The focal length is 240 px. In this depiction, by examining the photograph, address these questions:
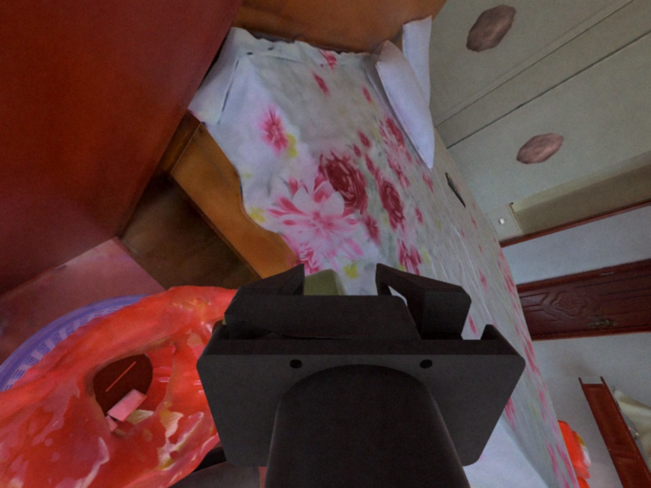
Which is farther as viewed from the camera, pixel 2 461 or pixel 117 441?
pixel 117 441

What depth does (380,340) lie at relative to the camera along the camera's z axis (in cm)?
7.7

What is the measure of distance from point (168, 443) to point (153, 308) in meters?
0.203

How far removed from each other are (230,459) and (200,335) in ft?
1.277

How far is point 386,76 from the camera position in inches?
32.13

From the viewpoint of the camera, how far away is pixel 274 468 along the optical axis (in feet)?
0.203

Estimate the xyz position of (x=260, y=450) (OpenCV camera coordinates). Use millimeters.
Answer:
(-25, 81, 94)

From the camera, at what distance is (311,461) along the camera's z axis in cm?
5.5

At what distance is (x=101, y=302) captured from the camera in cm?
35.0

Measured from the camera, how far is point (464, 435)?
0.090 metres

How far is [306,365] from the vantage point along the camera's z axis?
74mm

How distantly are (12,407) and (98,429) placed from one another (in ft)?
0.507

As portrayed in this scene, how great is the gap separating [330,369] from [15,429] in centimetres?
40.5

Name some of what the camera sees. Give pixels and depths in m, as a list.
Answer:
- small pink block (129,402): 0.457 m
- white pillow (392,76): 0.833 m

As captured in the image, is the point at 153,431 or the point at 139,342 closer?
the point at 139,342

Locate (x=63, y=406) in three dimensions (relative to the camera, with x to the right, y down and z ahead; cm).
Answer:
(-32.0, 19.9, 29.4)

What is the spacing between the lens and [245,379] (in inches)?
3.03

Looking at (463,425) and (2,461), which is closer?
(463,425)
